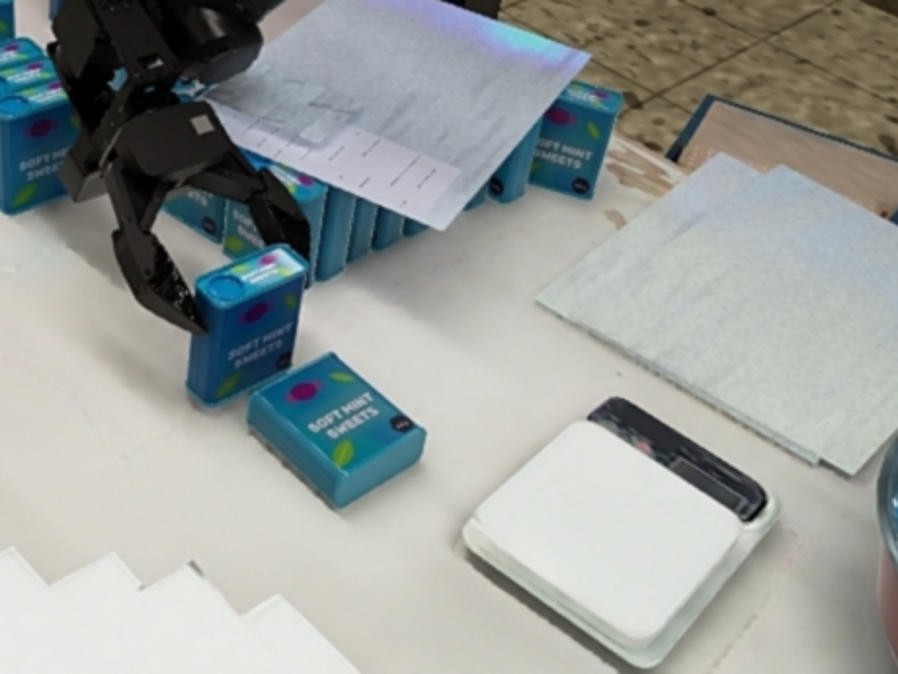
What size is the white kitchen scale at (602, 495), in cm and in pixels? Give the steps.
Actual size ≈ 15.0 cm
Edge pixels: (533, 457), (718, 590)
Size in pixels = √((718 - 533)² + (590 - 457)²) = 228 px
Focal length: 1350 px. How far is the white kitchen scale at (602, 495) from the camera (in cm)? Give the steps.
Distance from the camera = focal length × actual size / size in pixels = 1350 × 15.0 / 228 = 88.8 cm
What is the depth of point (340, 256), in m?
1.128
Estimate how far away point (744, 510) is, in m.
0.955
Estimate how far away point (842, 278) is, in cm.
121.2
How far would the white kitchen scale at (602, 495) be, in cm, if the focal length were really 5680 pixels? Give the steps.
Distance from the camera = focal length × actual size / size in pixels = 5680 × 15.0 / 228 = 373.7 cm
